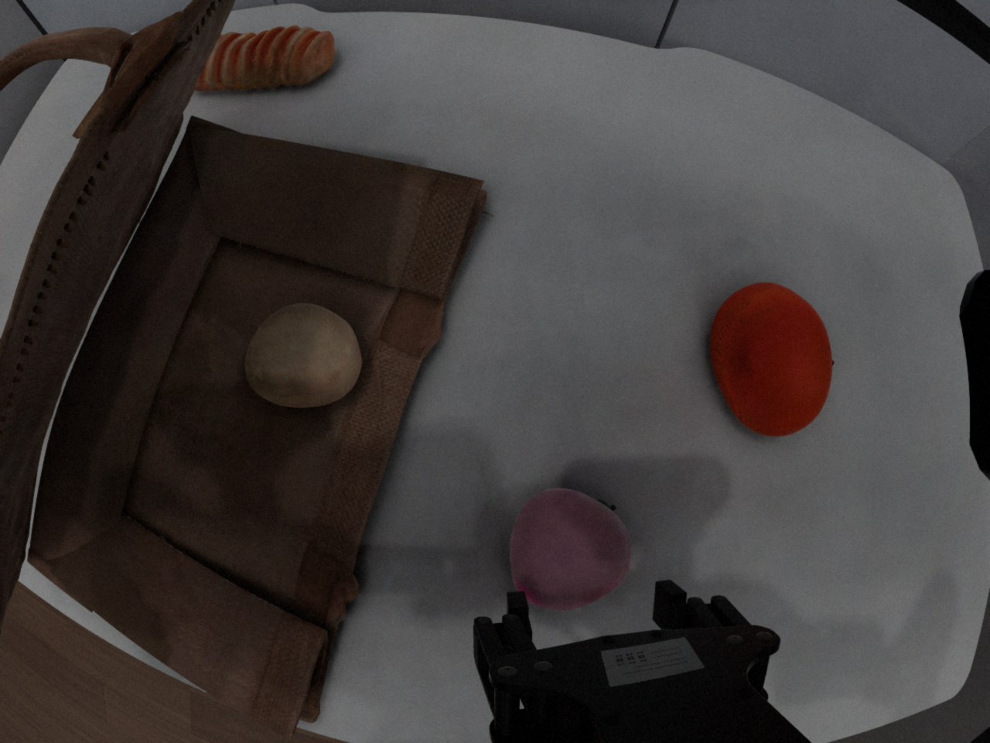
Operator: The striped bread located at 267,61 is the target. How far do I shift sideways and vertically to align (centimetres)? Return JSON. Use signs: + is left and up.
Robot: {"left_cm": 22.3, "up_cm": 36.0}
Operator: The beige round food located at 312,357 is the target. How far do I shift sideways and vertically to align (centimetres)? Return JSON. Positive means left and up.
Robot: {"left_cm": 13.0, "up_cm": 11.1}
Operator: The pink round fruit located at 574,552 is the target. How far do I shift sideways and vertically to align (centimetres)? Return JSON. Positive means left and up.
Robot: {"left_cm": 0.4, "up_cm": 1.9}
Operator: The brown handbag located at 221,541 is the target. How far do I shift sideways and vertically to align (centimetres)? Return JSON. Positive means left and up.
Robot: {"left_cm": 20.7, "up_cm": 0.2}
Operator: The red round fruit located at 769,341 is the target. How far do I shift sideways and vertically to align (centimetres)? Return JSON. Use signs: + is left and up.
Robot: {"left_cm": -11.6, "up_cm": 12.2}
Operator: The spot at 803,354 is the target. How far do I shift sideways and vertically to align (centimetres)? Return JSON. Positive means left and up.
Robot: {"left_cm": -13.7, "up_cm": 11.4}
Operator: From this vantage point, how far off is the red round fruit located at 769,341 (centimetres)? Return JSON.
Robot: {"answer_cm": 23.4}
